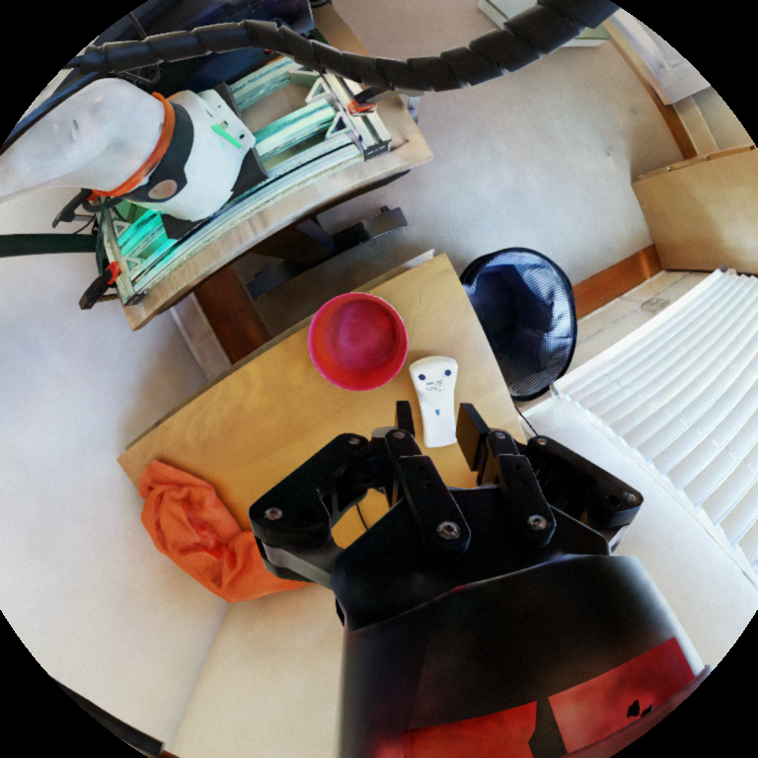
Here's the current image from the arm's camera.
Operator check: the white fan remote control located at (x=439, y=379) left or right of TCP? right
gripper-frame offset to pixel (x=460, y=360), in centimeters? right: 8.2 centimeters; down: 3.3 centimeters; forward: 24.6 centimeters
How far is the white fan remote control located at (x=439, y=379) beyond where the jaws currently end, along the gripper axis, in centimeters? about 20.7 centimeters
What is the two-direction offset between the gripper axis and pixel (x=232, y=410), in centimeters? left: 26.7 centimeters; down: 11.6 centimeters
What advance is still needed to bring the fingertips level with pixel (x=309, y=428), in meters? about 0.251 meters
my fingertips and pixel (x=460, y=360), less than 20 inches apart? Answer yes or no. yes
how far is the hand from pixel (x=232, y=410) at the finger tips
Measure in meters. about 0.387 meters
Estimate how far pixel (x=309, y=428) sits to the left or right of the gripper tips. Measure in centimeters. left: 13.7 centimeters
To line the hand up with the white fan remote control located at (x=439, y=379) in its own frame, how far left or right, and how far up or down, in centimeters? right: 4.6 centimeters; down: 4.7 centimeters
